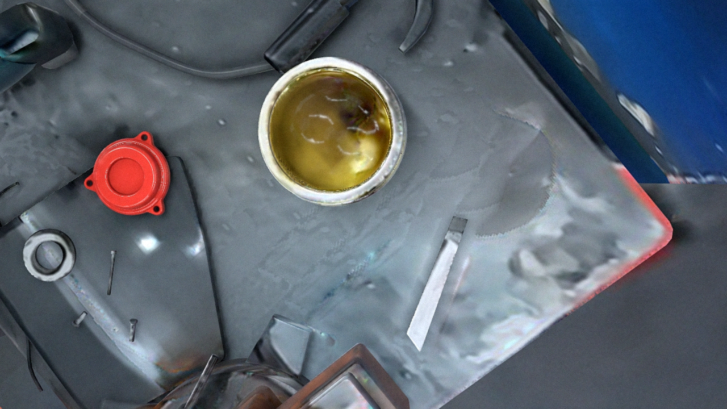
Between the open metal tin at pixel (309, 133) and the grey cable at pixel (207, 73), how far is it? Use millimeters. Digits only.
Answer:
99
Between the white strip at pixel (416, 328) and the red round cap at pixel (132, 168), how far is it? Use millimeters. Digits only.
Answer:
260
Between the metal washer ring at pixel (41, 270) and point (80, 115), how far is it? Use millimeters. Digits only.
Answer:
132
Between point (305, 393) and point (158, 368), how far is it? Use millimeters. Digits only.
Answer:
151
Between point (377, 350) and point (70, 338), how far is it? Use millimeters. Digits only.
Answer:
253
